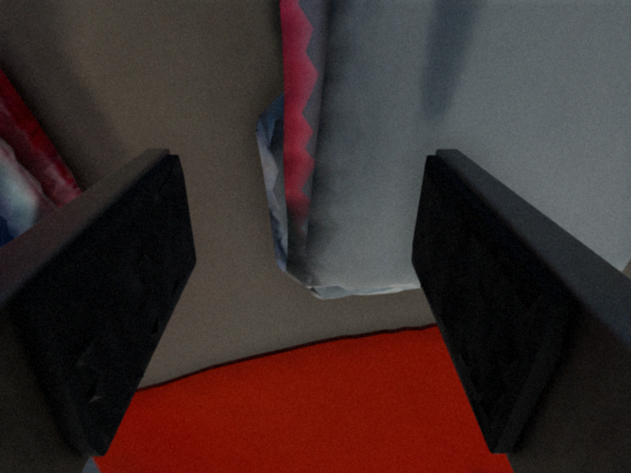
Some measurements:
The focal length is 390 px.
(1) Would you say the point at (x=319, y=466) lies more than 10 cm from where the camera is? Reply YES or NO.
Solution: YES
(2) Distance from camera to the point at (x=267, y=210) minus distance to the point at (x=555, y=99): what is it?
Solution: It's 5.9 cm farther away.
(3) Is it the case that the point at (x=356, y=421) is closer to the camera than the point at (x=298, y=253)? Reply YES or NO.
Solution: NO
